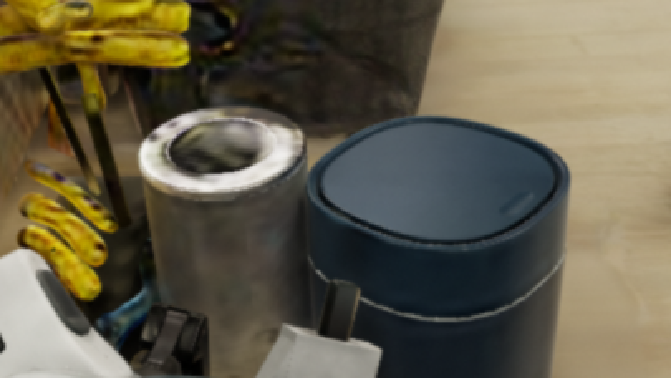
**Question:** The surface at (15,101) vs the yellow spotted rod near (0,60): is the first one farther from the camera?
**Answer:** yes

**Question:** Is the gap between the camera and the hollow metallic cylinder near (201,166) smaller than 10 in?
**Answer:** no

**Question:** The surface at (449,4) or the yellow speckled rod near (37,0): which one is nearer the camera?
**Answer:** yellow speckled rod near (37,0)

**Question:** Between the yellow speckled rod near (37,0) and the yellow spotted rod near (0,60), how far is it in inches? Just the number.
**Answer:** 1.7

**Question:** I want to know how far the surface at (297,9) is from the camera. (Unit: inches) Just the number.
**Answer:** 35.0

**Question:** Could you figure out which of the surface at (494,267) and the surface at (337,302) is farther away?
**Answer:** surface at (494,267)

